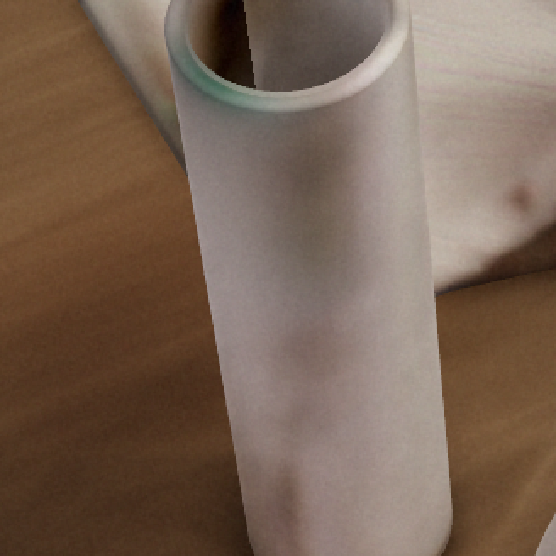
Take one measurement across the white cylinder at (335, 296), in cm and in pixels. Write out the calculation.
Physical span ~ 5.4 cm
Opposite edges: (210, 307), (433, 289)
Span in pixels = sqrt((433 - 210)**2 + (307 - 289)**2) = 224 px
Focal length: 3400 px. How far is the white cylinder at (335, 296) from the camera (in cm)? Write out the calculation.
Depth = focal length * physical span / span in pixels = 3400 * 5.4 / 224 = 82.0 cm
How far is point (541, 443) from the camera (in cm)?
92.1
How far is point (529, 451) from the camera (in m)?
0.919
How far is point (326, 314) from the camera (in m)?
0.792
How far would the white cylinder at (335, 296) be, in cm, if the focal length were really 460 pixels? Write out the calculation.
Depth = focal length * physical span / span in pixels = 460 * 5.4 / 224 = 11.1 cm
